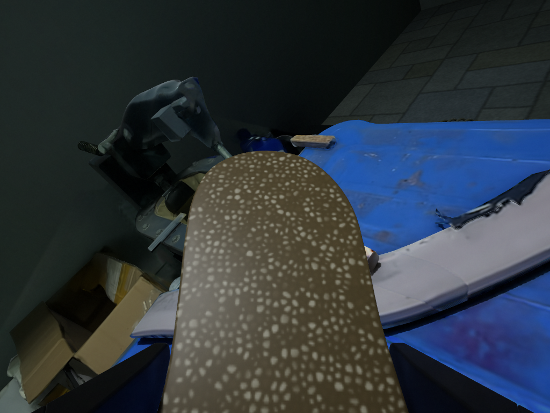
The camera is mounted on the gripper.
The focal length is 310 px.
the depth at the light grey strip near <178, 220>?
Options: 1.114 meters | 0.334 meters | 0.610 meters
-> 0.610 meters
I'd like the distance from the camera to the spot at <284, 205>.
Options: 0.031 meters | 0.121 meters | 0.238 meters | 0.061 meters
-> 0.121 meters
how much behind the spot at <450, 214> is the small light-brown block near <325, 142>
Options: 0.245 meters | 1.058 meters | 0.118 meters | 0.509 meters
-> 0.118 meters
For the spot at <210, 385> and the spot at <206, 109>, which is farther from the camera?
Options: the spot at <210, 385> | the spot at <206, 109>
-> the spot at <206, 109>
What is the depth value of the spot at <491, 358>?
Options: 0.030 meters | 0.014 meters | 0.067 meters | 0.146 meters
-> 0.146 meters
